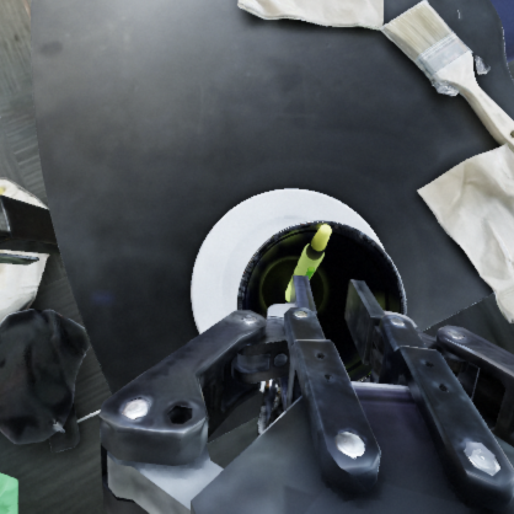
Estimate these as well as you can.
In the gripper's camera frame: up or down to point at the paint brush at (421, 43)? In the wrist camera image, pointing straight at the paint brush at (421, 43) requires the gripper to move up.
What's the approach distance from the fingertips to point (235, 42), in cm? The along-axis distance from the fingertips to point (235, 42) works out to 24.9 centimetres.
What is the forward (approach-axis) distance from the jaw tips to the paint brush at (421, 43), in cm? To be level with the paint brush at (421, 43), the gripper must still advance 24.3 centimetres.
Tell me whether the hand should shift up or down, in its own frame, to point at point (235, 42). To aim directly at point (235, 42), the end effector must shift, in its own frame, up.
